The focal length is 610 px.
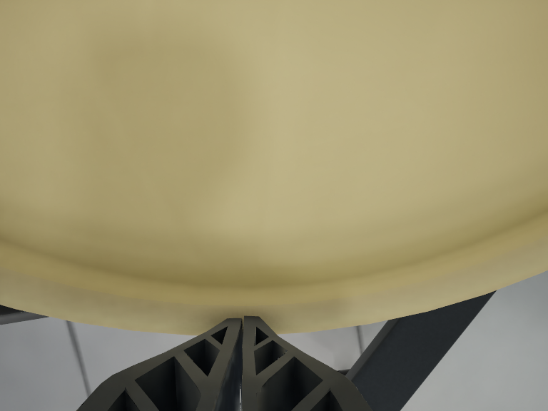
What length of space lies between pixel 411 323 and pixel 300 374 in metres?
0.818

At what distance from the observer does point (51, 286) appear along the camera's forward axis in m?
0.114

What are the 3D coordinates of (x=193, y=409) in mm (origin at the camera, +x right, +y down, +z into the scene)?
(-11, 28, 85)

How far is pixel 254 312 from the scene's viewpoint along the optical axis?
0.379 feet

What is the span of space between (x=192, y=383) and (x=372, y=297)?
4.4 cm

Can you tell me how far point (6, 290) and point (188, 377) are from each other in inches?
1.88

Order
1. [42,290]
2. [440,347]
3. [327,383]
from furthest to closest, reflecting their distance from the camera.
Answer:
[440,347]
[42,290]
[327,383]

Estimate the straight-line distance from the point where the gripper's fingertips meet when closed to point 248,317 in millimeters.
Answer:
13

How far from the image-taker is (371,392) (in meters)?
0.895

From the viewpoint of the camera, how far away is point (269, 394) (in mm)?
85

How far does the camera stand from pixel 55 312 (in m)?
0.116

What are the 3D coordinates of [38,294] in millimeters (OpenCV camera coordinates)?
(-44, 17, 114)

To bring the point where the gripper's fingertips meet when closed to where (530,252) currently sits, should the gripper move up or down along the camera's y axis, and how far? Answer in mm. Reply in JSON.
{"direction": "up", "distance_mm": 20}

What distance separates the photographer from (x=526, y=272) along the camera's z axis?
114mm

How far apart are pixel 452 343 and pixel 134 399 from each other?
2.840 feet

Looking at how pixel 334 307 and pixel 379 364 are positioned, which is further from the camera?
pixel 379 364

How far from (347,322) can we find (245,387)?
4.0cm

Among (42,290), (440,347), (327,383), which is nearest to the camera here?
(327,383)

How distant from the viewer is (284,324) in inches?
4.58

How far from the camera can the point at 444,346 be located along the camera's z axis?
34.69 inches

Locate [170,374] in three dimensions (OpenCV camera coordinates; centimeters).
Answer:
(-1.6, 2.6, 9.3)

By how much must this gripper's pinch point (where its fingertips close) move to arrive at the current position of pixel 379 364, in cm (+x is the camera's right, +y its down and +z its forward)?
(15.8, 20.1, 76.2)

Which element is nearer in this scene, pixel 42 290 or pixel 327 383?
pixel 327 383

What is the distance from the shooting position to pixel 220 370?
0.285ft

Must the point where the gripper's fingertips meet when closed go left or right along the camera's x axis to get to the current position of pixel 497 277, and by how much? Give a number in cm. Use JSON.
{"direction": "right", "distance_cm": 4.8}

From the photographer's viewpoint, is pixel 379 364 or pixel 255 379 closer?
pixel 255 379
